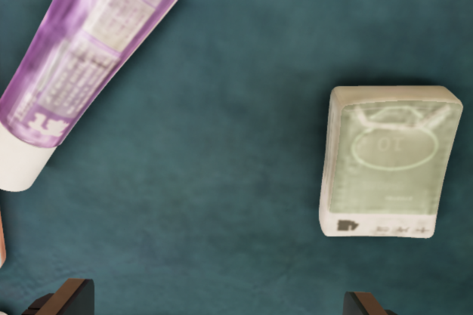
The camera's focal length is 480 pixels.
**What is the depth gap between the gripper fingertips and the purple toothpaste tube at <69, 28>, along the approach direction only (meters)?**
0.060 m

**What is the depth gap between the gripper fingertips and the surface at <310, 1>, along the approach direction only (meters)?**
0.077 m

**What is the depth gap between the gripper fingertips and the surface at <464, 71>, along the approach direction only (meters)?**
0.085 m

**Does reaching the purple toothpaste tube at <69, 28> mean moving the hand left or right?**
Left

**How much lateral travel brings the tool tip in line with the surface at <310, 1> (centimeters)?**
3.9 cm to the right

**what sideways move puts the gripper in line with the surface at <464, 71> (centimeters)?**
11.2 cm to the right

